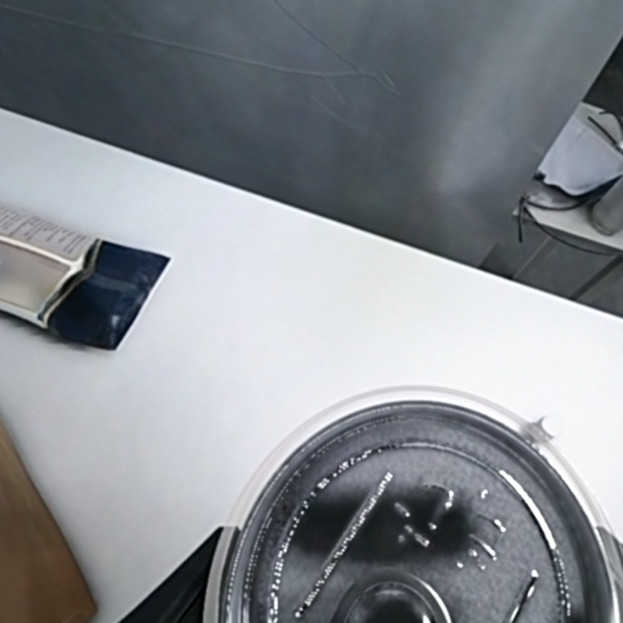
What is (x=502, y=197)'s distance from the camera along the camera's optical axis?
0.66 meters

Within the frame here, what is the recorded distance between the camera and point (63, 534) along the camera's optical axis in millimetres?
354

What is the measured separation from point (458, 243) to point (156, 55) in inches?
24.12

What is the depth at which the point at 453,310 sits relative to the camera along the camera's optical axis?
1.485ft

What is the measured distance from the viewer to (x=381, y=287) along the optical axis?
1.513ft

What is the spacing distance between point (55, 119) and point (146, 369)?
87.8 centimetres

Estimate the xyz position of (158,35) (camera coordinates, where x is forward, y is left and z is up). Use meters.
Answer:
(0.764, 0.235, 0.450)

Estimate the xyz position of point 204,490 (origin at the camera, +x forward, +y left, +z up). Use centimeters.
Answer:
(36.8, 7.7, -13.9)

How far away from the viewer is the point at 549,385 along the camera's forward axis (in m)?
0.42

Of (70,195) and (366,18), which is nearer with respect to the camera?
(70,195)

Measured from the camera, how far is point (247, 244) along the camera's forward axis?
47.6 centimetres

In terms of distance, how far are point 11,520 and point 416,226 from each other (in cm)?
67.9

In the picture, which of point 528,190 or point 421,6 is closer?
point 421,6

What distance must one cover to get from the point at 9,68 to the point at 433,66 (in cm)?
83.6

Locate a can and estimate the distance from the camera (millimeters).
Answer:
(366,562), 75 millimeters

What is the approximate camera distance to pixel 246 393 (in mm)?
404

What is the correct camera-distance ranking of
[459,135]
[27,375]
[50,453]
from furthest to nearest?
1. [459,135]
2. [27,375]
3. [50,453]

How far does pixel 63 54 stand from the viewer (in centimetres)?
88.5
